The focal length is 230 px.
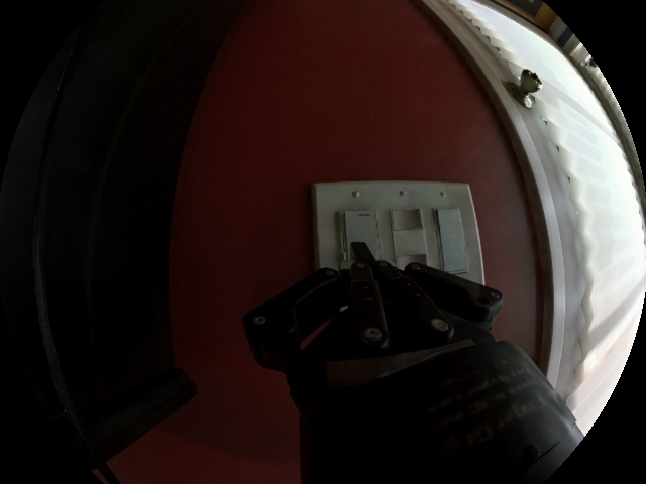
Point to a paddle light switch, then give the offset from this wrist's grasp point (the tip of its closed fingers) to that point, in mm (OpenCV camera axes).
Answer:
(455, 255), offset (100, 4, 17)

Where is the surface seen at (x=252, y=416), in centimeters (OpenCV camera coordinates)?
(-7.0, 17.5, 17.0)

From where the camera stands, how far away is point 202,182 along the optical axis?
0.21m

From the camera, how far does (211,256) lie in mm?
199

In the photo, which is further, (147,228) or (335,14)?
(335,14)

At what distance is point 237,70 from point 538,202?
45.5 cm

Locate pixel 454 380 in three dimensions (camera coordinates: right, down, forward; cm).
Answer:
(2.4, 2.5, 3.1)

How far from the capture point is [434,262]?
0.621ft

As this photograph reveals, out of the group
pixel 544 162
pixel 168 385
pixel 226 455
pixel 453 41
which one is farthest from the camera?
pixel 453 41

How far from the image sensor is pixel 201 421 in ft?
0.55

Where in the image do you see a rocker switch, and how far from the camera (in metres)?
(400, 218), 0.196 metres

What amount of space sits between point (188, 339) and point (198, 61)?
308mm

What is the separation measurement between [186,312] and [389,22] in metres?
0.57

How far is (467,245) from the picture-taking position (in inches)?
7.53

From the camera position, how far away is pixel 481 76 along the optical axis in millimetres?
234

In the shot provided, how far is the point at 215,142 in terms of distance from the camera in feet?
0.73

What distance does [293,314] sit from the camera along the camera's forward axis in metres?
0.09

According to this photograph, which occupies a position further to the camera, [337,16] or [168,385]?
[337,16]

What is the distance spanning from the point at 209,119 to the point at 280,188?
0.15 meters

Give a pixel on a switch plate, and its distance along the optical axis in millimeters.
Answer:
[325, 232], 196 millimeters
